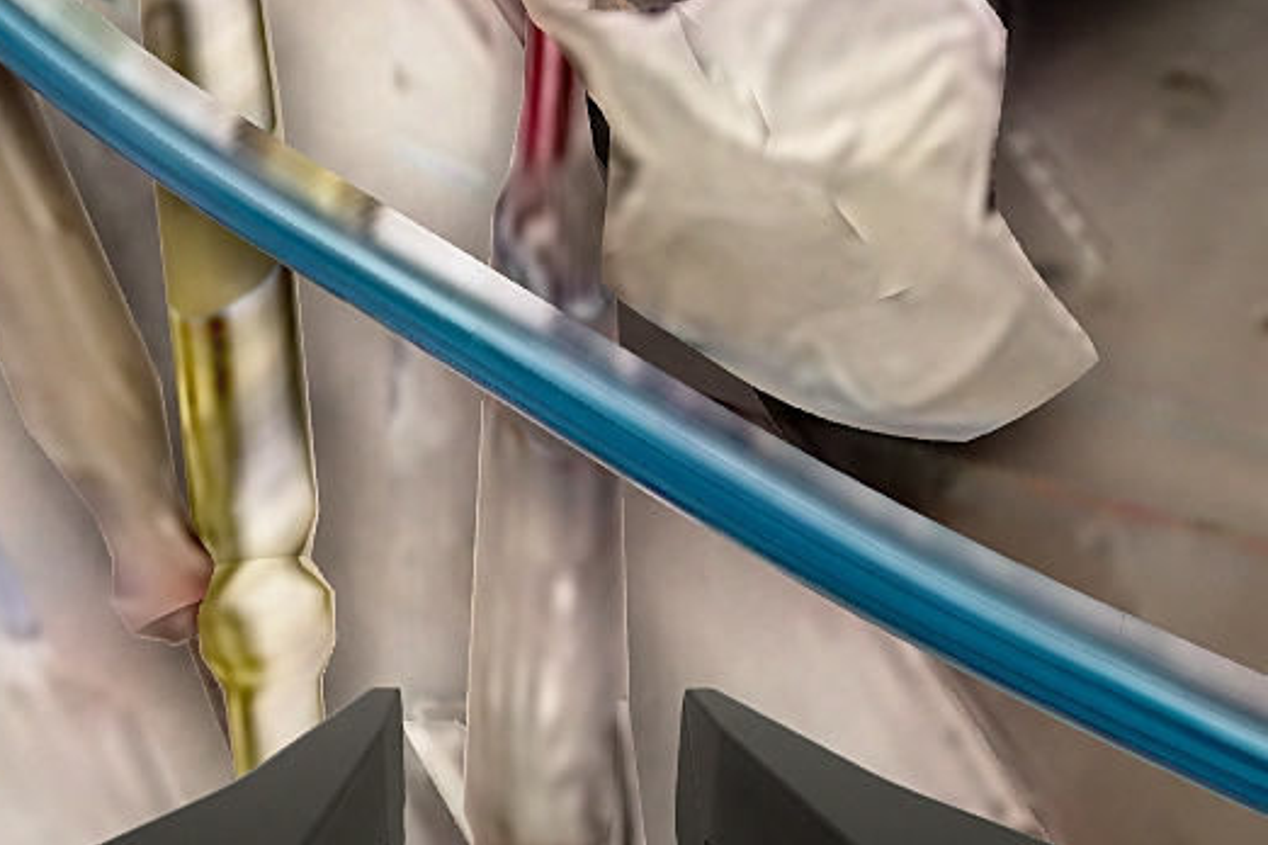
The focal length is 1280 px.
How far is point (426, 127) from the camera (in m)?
0.150
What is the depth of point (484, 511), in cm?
13.1
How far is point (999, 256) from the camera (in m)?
0.133
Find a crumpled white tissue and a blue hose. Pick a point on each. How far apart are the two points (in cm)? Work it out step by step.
Crumpled white tissue: at (829, 178), depth ≈ 12.2 cm
Blue hose: at (202, 139), depth ≈ 12.5 cm
Offset in the image plane ≈ 6.1 cm
Depth offset = 12.5 − 12.2 = 0.3 cm
Distance = √(offset in the image plane² + depth offset²) = √(6.1² + 0.3²) = 6.1 cm
